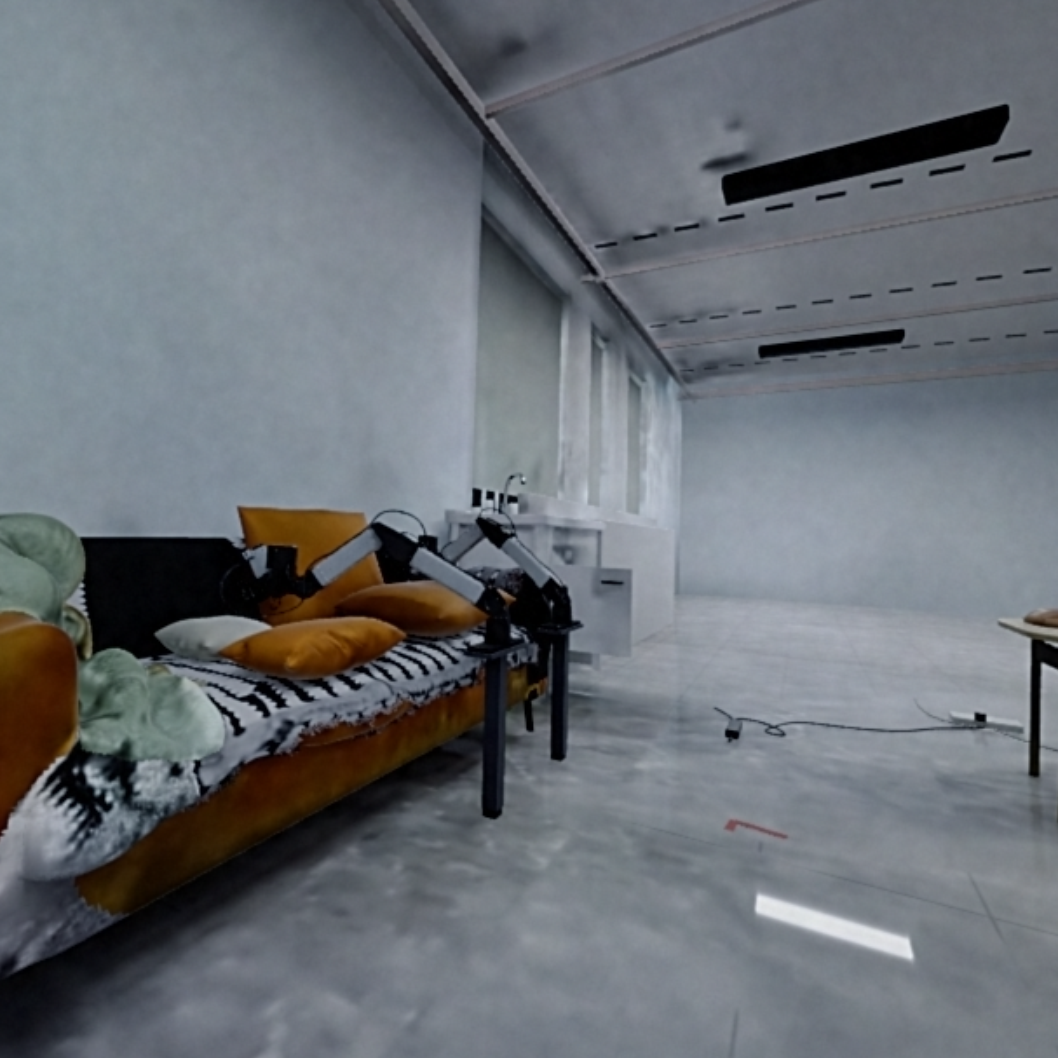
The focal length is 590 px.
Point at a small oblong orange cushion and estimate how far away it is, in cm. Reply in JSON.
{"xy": [351, 644], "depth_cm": 124.6}
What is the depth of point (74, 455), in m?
1.432
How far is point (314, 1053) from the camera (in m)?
0.783
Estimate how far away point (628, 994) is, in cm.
90.4
